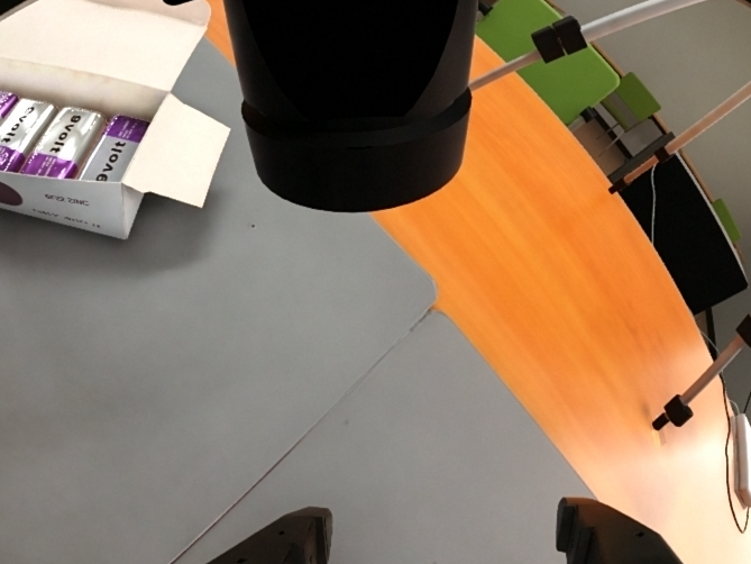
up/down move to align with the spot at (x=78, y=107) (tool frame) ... Up by 13 centimeters.
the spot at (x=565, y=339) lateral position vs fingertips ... Right by 12 centimeters.
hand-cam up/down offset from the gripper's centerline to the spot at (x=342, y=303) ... Up by 4 centimeters.
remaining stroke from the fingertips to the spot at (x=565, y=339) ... 19 centimeters.
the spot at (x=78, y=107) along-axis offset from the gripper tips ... 5 centimeters.
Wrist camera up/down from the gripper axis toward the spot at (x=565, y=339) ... Up.
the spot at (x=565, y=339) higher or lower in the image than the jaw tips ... Higher.
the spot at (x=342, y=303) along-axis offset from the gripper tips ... 10 centimeters.
